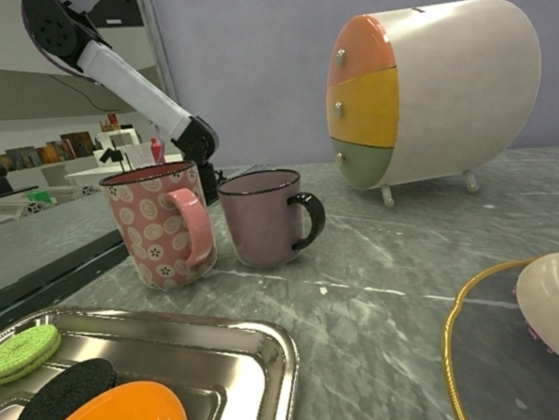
> In this photo, does point x=9, y=399 lie less than 70 millimetres from the point the shot was taken from? (yes/no)
No.
> what is distance between the green cookie at x=21, y=347 and the purple mug at x=260, y=201
About 210 millimetres.
> How much farther off is point x=234, y=63 than point x=441, y=82?
About 437 millimetres.
> Find the depth of the purple mug at x=260, y=201.
About 216 millimetres.
> Which is at less depth: point x=225, y=152 or point x=557, y=309?
Point x=557, y=309.
> How far apart are point x=77, y=241 and point x=358, y=121 in real space, point to point?
About 477 millimetres.
> Report the depth value at the green cookie at x=21, y=347.
About 175 millimetres.
